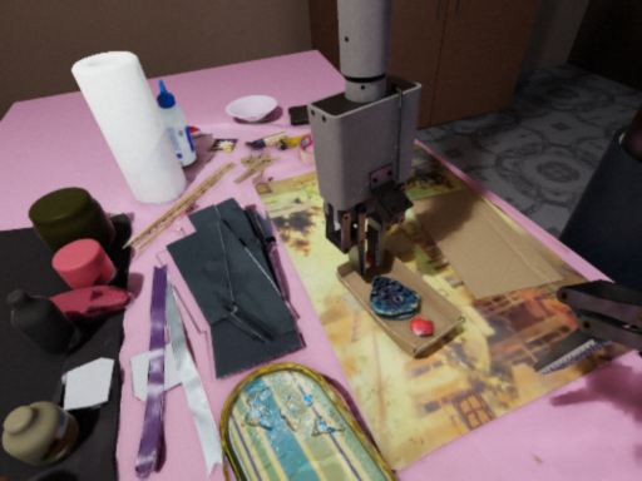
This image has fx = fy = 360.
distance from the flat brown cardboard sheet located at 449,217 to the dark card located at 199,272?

About 36.8cm

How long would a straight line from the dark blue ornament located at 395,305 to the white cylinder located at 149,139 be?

About 44.2cm

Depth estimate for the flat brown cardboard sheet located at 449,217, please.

About 54.8cm

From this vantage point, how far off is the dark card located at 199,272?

About 47.9cm

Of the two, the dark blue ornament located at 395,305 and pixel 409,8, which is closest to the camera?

The dark blue ornament located at 395,305

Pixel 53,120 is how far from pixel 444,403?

About 107.7cm

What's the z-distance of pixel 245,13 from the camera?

About 191.9cm

